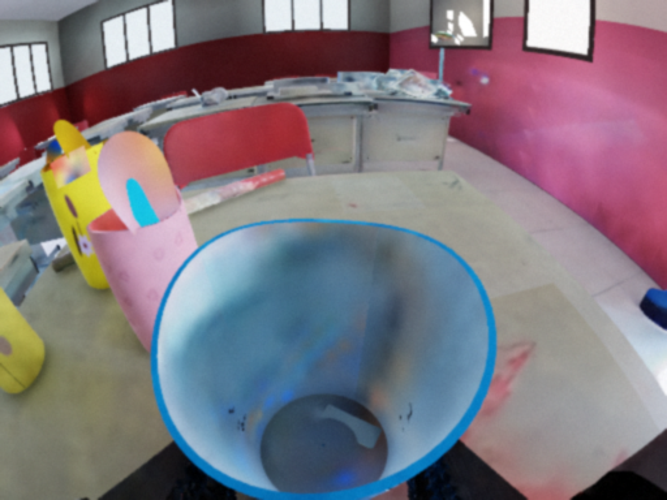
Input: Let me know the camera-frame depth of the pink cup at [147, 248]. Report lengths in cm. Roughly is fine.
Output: 13
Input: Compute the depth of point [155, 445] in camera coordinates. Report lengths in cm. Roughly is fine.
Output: 12
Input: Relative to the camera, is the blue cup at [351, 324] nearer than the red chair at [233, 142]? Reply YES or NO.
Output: YES
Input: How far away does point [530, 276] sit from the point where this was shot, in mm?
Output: 228
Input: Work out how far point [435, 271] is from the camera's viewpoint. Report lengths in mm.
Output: 67
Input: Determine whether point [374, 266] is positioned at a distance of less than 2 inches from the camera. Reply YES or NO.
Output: NO
